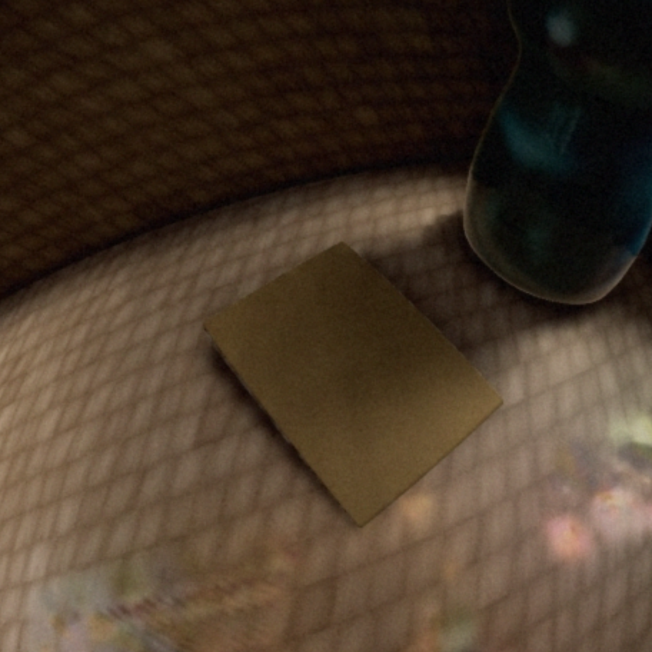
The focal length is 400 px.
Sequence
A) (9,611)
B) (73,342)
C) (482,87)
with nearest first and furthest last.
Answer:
(9,611)
(73,342)
(482,87)

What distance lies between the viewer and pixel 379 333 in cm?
10.0

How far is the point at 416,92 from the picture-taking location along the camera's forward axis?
133 mm

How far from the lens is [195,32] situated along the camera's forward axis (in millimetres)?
95

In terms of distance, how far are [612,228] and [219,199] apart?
0.132m

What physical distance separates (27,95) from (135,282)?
0.252 ft

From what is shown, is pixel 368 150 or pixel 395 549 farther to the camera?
pixel 368 150

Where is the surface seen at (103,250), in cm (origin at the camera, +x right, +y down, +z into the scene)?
(-8.8, -3.4, 14.3)

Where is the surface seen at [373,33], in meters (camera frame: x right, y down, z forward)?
(0.015, -0.100, 0.111)

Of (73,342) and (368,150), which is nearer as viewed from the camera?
(73,342)

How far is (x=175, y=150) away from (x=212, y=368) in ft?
0.260

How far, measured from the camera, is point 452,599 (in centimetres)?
6.6

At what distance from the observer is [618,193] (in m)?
0.077

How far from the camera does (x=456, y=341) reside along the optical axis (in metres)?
0.105

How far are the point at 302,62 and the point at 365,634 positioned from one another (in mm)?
159

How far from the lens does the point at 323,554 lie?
74 mm

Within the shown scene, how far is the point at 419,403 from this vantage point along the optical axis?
0.296ft
